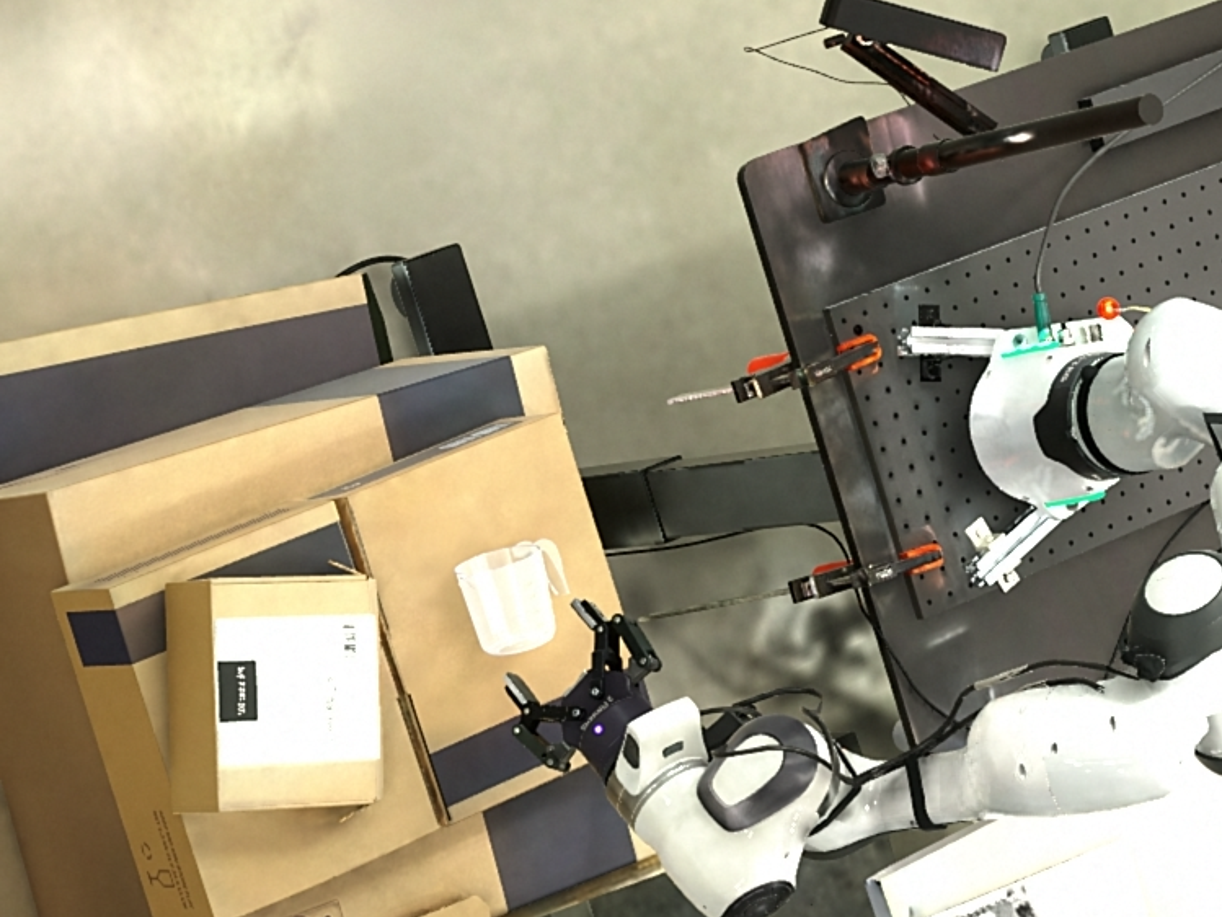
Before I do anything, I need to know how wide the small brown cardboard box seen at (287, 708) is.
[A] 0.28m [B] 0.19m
B
